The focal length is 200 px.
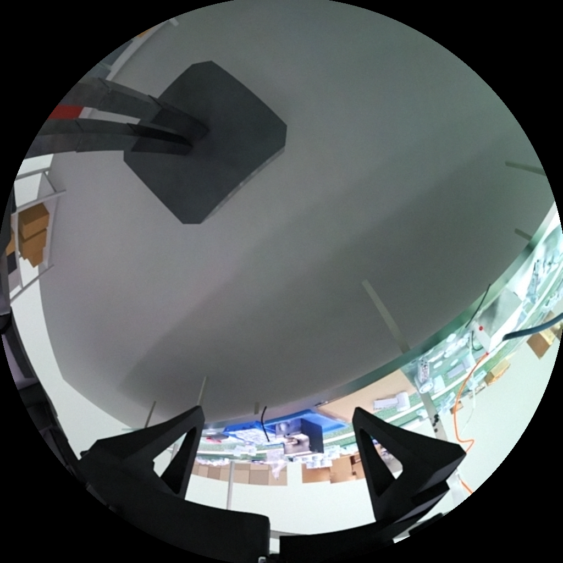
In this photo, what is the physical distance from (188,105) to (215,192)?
42.4cm

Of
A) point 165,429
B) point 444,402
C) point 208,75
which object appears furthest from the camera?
point 444,402

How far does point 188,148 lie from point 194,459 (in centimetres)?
87.1

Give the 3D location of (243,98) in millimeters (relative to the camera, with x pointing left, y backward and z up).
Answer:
(145, -515, 704)

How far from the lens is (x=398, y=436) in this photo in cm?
5.7

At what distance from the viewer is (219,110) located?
53.7 centimetres

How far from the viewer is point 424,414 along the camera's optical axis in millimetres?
806

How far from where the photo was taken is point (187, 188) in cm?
69.9

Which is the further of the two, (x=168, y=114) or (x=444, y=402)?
(x=444, y=402)

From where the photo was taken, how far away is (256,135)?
0.603 metres

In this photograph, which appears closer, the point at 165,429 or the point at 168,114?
the point at 165,429

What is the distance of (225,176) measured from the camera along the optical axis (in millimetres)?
685

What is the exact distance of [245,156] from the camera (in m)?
0.647

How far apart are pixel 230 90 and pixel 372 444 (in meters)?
0.970

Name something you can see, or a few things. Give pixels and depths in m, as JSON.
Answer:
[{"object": "white handheld fan", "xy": [402, 403], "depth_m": 0.534}, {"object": "blue plastic tray", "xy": [329, 424], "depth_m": 0.703}, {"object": "white box", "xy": [487, 329], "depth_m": 0.347}]

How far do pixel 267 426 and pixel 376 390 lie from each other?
1.508 feet

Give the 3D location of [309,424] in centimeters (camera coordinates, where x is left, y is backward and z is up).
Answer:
(-11.5, -64.9, -58.4)

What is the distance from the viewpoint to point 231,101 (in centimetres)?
51.9
